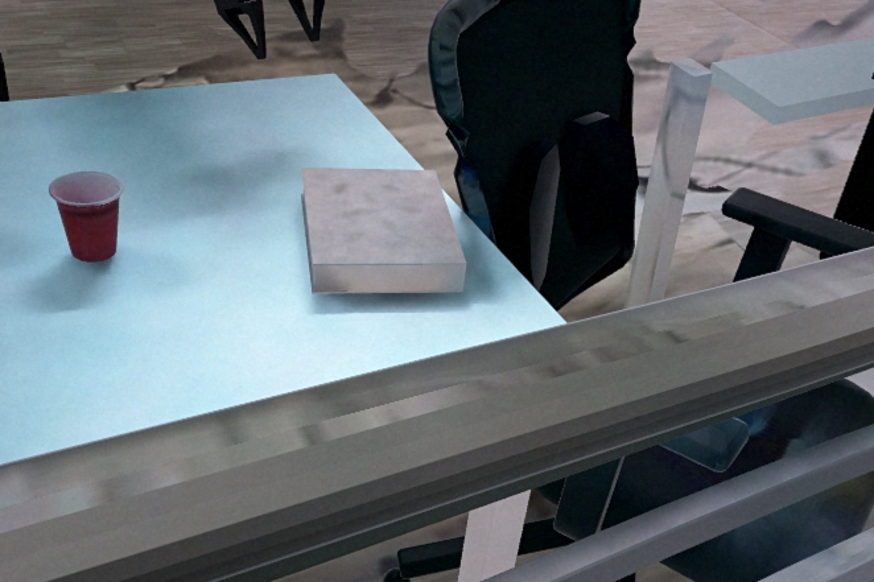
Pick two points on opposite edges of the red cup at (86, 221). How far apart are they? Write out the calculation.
Real size ≈ 10.0 cm
Endpoints: (86, 170), (86, 262)
Size in the image = 262 − 170 = 92 px
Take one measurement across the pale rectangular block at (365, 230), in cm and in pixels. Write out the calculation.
Real size ≈ 17.4 cm
Endpoints: (305, 231), (455, 229)
Size in the image = √((455 − 305)² + (231 − 229)²) = 150 px
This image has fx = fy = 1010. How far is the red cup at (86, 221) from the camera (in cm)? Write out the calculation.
Depth = focal length × real size / size in the image = 1010 × 10.0 / 92 = 109.8 cm
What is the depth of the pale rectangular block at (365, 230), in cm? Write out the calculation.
Depth = focal length × real size / size in the image = 1010 × 17.4 / 150 = 117.2 cm
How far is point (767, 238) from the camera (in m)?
1.62
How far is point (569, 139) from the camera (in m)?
1.47
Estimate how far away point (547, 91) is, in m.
1.42
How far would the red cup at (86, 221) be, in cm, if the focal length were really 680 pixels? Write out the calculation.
Depth = focal length × real size / size in the image = 680 × 10.0 / 92 = 73.9 cm
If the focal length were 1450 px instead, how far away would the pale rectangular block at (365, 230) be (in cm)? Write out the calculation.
Depth = focal length × real size / size in the image = 1450 × 17.4 / 150 = 168.2 cm
